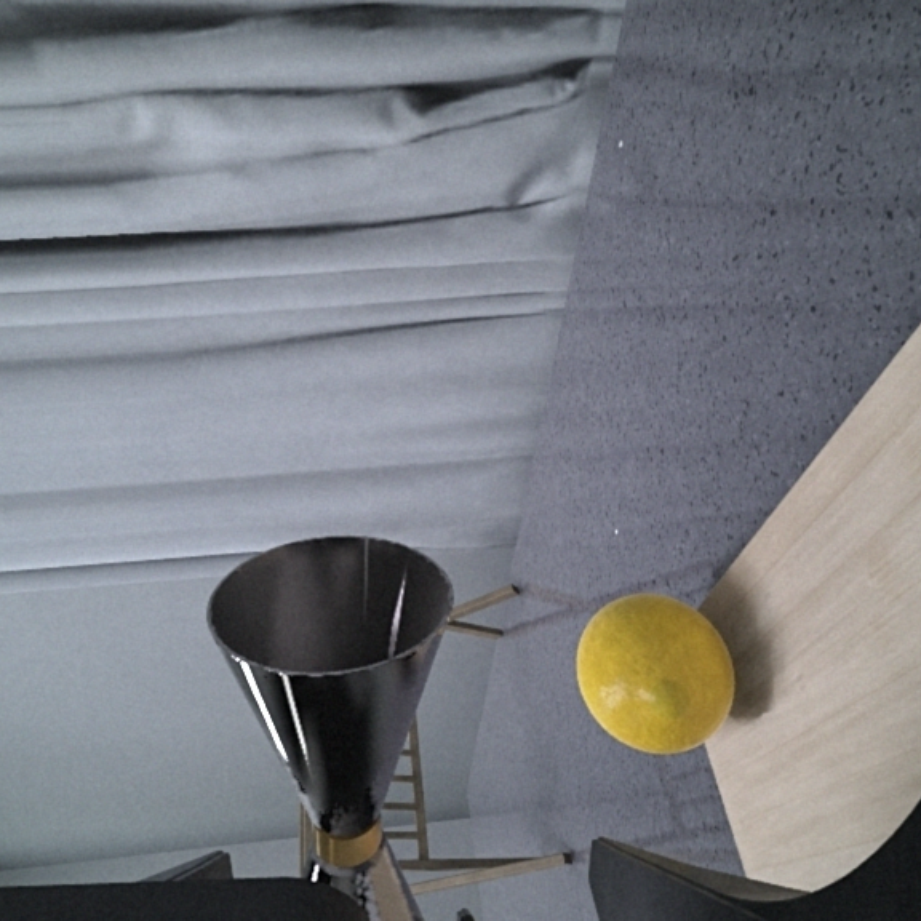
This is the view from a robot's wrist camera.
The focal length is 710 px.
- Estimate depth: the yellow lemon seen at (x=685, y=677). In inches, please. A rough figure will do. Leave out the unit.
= 11
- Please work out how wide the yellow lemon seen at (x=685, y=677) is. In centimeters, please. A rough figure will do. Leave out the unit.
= 6
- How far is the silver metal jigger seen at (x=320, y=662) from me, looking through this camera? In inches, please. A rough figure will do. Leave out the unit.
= 5
